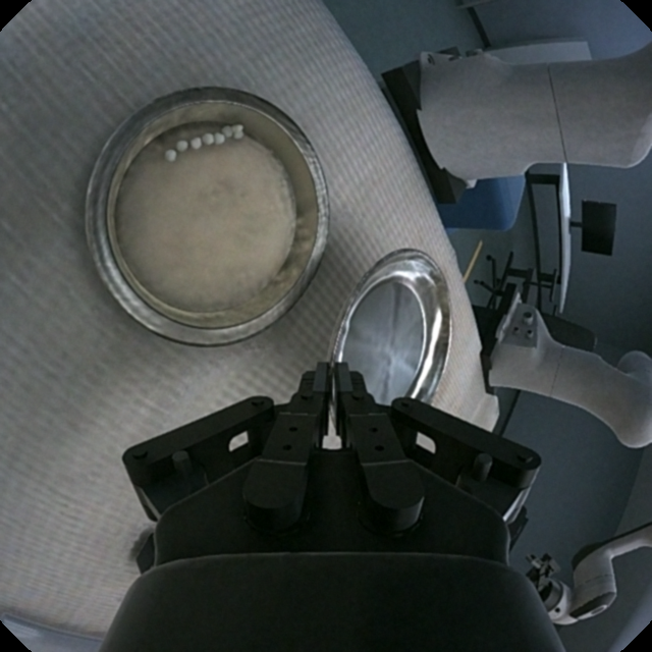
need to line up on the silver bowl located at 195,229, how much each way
71 mm left, 80 mm up.

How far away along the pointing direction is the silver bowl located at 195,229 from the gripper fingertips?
9 mm.

